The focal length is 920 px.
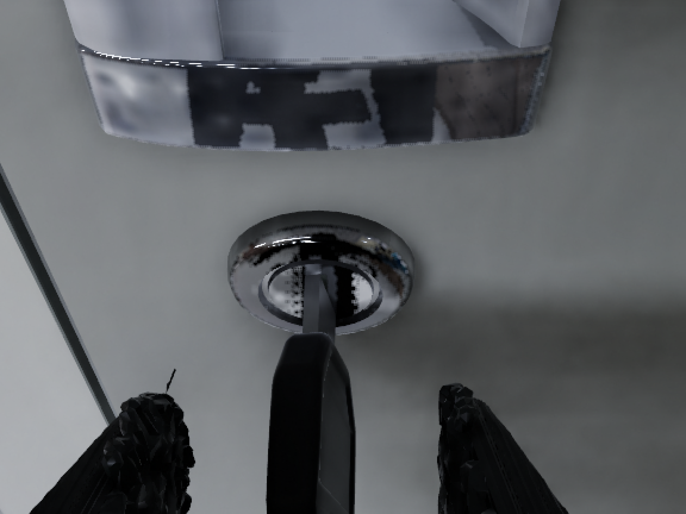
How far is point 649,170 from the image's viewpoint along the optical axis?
0.313 ft

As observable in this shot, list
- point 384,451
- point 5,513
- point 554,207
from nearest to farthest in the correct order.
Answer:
point 554,207
point 384,451
point 5,513

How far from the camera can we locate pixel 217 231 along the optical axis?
0.10 m

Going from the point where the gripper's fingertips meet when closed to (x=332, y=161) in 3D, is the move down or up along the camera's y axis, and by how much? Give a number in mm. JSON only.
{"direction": "up", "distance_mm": 29}

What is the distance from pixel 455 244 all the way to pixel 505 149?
0.02 meters

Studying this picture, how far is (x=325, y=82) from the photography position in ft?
0.27

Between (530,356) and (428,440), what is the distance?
3.1 centimetres

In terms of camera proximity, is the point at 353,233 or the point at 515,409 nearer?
the point at 353,233

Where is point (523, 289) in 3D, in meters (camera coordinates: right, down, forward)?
(0.022, 0.004, 0.114)

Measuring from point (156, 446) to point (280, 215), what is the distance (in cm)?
3.0

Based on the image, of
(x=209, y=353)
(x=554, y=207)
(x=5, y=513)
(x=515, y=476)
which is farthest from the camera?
(x=5, y=513)

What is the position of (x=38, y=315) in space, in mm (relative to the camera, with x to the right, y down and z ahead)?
(-40, 8, 122)

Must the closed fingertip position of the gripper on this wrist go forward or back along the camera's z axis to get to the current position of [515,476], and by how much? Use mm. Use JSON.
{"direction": "back", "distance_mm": 22}

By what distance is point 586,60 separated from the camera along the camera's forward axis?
3.28 inches

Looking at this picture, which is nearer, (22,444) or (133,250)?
(133,250)

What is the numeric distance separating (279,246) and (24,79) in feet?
0.10

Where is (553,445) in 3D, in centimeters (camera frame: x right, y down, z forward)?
(3.5, 3.1, 15.2)

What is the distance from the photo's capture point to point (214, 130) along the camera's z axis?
8.6 centimetres

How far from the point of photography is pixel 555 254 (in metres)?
0.11

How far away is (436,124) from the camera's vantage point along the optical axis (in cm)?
8.6

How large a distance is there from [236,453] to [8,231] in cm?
6.5

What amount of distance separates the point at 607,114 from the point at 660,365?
0.174 feet

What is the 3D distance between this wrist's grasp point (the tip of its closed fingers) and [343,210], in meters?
0.03

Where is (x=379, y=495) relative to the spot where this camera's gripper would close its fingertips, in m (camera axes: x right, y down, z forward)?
(0.010, 0.025, 0.070)

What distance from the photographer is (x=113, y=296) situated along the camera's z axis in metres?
0.12

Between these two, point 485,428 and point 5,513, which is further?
point 5,513

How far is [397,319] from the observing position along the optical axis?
12.0 cm
